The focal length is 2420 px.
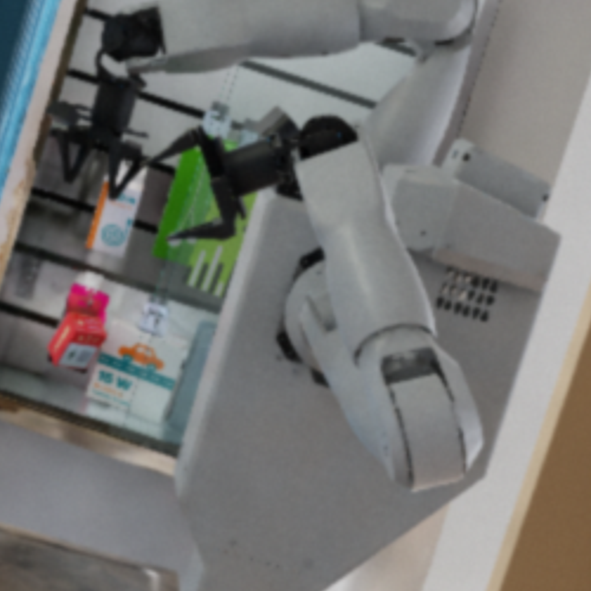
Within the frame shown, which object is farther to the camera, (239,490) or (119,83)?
(119,83)

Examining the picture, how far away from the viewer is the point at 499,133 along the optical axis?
3.564m

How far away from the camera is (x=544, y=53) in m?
3.560

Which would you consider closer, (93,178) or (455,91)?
(455,91)

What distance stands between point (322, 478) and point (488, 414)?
23.3 cm

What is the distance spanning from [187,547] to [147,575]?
39.15 inches

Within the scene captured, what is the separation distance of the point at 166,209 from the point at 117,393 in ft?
0.986

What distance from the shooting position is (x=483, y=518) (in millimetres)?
4181

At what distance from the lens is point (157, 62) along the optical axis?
11.134 ft

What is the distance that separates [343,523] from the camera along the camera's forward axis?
10.494 ft

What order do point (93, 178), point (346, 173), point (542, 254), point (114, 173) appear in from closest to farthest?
point (346, 173) < point (542, 254) < point (114, 173) < point (93, 178)

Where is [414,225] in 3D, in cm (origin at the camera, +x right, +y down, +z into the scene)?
(15.4, -9.0, 313.3)

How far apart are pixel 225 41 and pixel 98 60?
0.181 m

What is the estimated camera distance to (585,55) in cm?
358.4

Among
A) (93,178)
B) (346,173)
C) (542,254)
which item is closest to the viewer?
(346,173)

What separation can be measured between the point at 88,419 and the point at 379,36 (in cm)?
72.3

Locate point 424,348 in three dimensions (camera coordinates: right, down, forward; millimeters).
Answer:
(141, 58, 2649)

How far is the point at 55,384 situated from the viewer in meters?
3.814

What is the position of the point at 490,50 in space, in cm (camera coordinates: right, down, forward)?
(28.2, -35.3, 353.7)

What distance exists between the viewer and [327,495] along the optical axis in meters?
3.191

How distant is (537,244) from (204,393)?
485 mm

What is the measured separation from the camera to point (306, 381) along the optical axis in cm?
316.7

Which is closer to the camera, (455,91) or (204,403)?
(204,403)
